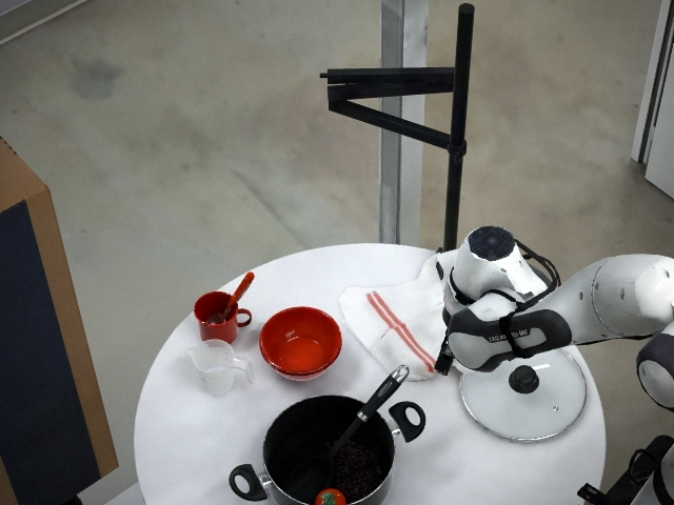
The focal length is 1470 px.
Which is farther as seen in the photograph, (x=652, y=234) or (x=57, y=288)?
(x=652, y=234)

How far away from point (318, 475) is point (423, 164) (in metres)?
1.696

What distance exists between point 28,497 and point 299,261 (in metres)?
0.895

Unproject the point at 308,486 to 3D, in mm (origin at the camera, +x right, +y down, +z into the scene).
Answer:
(-54, 439, 2745)

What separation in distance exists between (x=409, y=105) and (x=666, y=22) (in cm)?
100.6

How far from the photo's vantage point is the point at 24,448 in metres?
2.334

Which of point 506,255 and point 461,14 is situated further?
point 461,14

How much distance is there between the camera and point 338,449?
8.935ft

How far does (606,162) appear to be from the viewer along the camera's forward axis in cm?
427.8

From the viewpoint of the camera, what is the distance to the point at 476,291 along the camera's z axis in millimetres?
2219

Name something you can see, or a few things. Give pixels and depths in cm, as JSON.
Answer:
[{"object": "black spoon", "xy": [298, 481], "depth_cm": 274.7}, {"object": "clear measuring cup", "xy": [211, 367], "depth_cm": 292.9}, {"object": "red bowl", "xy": [290, 332], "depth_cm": 295.8}, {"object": "red-handled utensil", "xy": [241, 288], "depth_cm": 289.9}]

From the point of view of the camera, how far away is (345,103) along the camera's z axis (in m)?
2.859

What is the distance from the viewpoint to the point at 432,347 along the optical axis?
2.922m

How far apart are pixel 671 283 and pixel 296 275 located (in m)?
1.314

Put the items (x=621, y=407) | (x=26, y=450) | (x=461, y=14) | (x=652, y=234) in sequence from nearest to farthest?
(x=26, y=450)
(x=461, y=14)
(x=621, y=407)
(x=652, y=234)

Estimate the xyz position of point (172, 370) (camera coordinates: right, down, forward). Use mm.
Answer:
(-329, 237, 2931)

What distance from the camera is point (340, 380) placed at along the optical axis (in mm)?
2909

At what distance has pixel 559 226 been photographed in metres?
4.122
